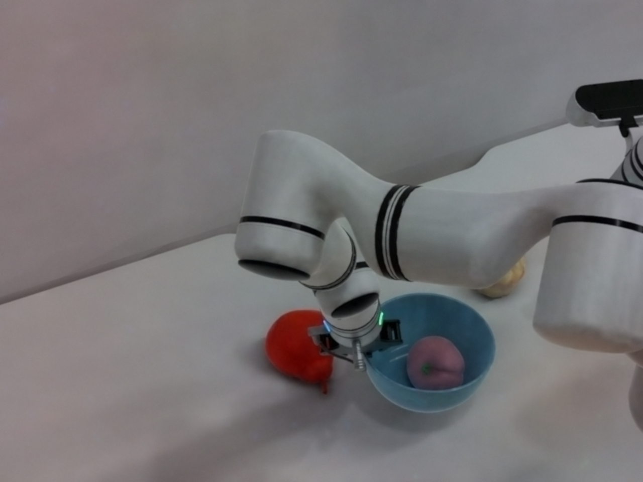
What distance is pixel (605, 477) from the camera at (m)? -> 1.68 metres
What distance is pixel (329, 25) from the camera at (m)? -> 1.80 metres
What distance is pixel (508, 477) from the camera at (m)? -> 1.67 metres
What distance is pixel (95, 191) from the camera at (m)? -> 1.79 metres
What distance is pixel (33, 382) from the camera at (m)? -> 1.74 metres
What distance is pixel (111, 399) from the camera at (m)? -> 1.73 metres
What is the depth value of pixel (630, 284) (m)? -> 1.00 metres
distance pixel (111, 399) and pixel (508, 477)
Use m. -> 0.45 metres
